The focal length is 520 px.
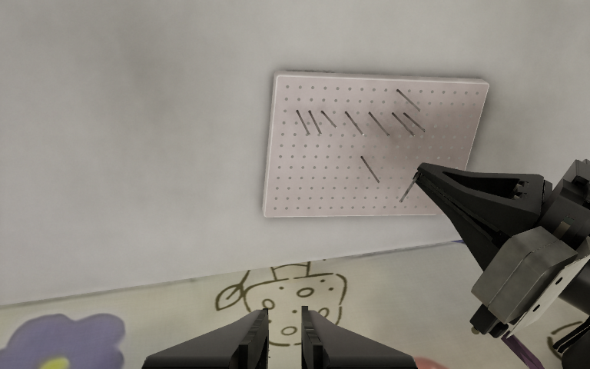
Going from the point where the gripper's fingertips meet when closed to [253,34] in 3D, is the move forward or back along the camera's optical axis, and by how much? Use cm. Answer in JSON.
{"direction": "forward", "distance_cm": 18.5}

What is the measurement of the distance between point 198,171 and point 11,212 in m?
0.154

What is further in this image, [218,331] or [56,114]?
[56,114]

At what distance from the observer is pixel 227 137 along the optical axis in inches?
16.50

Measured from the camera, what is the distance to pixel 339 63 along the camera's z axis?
1.333 feet

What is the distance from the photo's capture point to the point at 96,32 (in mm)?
366

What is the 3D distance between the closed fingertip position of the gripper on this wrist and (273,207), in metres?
0.245

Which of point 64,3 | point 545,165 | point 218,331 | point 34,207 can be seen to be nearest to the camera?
point 218,331

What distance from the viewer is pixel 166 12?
0.367 meters

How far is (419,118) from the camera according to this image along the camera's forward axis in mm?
427

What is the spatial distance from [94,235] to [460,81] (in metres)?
0.332

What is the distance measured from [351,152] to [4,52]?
26.8 centimetres

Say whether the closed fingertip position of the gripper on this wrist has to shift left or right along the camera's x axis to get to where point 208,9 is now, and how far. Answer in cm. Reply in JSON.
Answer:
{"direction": "left", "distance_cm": 5.8}

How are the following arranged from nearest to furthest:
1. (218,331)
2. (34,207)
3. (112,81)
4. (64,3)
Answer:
1. (218,331)
2. (64,3)
3. (112,81)
4. (34,207)

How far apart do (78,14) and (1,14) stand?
5.0 centimetres

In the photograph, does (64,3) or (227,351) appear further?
(64,3)

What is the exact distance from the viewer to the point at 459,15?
0.405 m

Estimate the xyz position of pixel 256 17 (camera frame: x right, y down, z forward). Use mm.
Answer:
(-28, -123, 379)

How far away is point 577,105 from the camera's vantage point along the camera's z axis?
0.462 meters

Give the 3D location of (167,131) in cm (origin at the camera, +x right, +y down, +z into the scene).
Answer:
(-10.1, -4.2, 40.8)

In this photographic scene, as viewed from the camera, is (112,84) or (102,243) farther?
(102,243)

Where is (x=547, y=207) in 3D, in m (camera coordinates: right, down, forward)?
(0.145, 0.013, 0.297)

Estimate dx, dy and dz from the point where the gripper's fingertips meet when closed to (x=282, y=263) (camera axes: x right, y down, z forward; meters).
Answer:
(-0.008, 0.021, 0.288)

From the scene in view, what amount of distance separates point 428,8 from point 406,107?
7.7cm

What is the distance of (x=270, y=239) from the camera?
47.3 centimetres

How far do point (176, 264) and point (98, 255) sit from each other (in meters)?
0.067

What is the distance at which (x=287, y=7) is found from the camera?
1.246 feet
